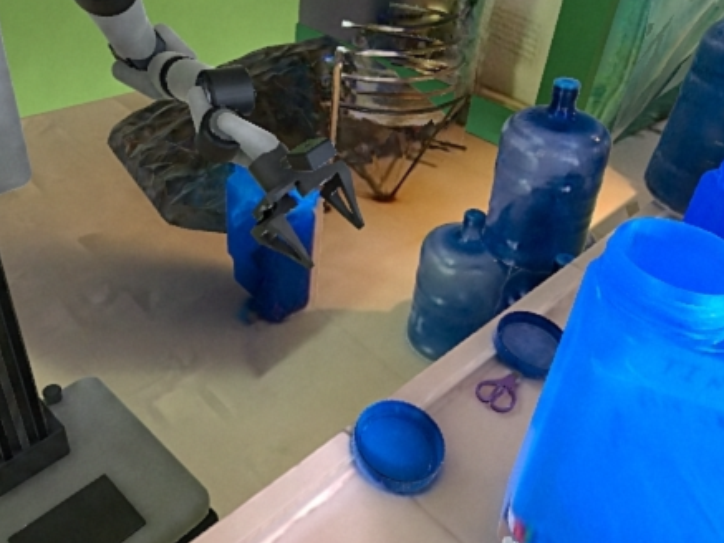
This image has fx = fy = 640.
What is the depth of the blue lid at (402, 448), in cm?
79.3
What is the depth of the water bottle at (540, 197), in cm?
156.9
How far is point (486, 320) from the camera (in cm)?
179.7
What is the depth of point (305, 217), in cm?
181.8
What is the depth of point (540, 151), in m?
1.454
